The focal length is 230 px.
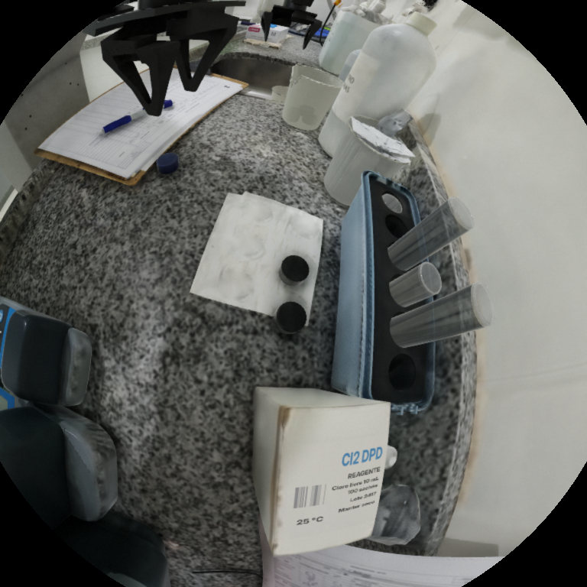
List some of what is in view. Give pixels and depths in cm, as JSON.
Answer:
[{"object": "white folded paper towel", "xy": [257, 240], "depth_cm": 21.3}, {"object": "blue cap", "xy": [167, 162], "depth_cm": 20.2}, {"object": "clear tube", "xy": [416, 283], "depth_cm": 13.3}, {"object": "white cardboard box", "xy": [301, 490], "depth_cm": 7.0}, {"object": "grey handheld meter", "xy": [72, 361], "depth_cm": 11.0}]

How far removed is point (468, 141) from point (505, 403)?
23.6 cm

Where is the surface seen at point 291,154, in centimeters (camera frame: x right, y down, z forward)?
(-0.3, -18.5, 27.3)

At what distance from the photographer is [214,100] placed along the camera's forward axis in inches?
10.59

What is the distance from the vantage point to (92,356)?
0.459 feet

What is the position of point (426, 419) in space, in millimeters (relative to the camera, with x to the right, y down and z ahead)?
(96, 92, 133)

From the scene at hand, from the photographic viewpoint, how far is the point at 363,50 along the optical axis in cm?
15.0

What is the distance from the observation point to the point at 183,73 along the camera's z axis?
136 mm

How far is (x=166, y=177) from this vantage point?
8.30 inches

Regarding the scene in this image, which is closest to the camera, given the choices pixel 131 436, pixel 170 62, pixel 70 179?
pixel 170 62

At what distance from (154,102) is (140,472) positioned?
0.986 ft

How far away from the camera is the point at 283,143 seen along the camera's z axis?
10.91 inches

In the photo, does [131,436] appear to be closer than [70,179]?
Yes

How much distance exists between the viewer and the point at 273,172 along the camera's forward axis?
252 millimetres

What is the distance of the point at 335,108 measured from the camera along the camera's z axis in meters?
0.230

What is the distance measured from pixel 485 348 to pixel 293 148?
0.316 m

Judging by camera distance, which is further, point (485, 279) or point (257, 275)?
point (257, 275)

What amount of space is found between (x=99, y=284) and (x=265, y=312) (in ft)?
0.516
